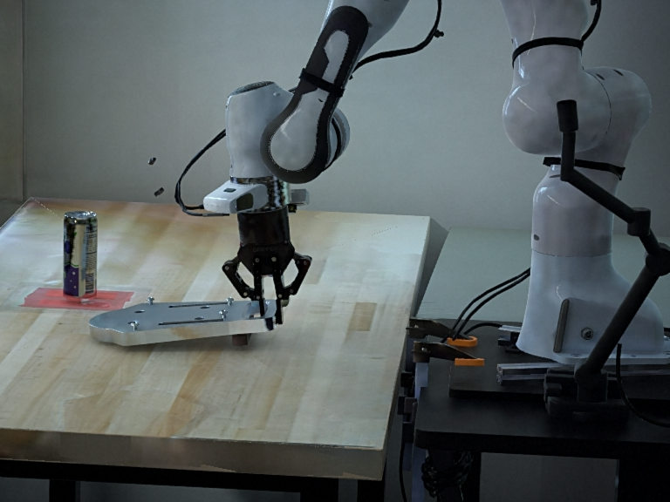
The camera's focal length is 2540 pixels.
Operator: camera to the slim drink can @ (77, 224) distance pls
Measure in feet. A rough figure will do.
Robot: 13
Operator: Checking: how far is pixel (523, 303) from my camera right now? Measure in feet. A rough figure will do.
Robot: 13
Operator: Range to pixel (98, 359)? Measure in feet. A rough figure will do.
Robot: 12
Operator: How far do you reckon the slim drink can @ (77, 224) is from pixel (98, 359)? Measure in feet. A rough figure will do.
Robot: 1
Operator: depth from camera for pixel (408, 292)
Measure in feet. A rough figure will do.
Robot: 13
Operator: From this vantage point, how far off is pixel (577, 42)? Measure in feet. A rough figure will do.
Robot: 11
